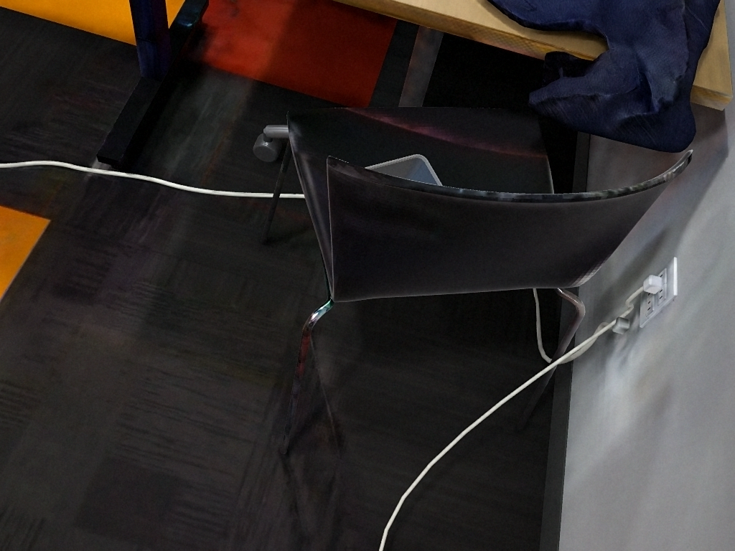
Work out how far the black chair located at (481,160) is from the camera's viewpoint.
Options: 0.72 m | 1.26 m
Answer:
1.26 m
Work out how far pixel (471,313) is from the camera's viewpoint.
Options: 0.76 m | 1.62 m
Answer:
1.62 m
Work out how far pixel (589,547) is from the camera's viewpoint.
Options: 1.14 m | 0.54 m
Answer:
1.14 m
